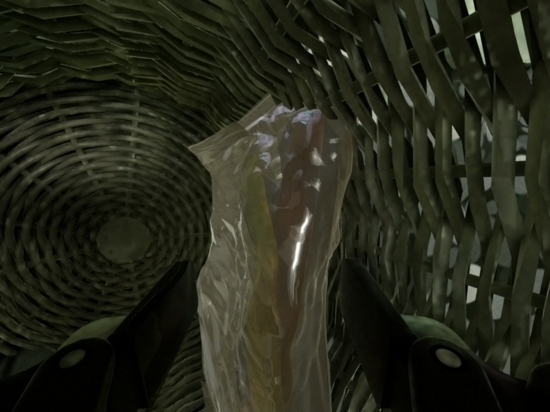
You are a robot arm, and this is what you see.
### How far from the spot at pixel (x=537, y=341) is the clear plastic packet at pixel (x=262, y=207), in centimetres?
7.4 cm

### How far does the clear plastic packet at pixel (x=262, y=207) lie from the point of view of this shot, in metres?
0.075 m

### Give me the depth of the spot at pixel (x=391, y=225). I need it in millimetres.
80 mm

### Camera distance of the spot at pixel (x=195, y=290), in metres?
0.090 m

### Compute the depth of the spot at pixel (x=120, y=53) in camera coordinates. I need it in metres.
0.105 m

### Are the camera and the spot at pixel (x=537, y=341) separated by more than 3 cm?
Yes

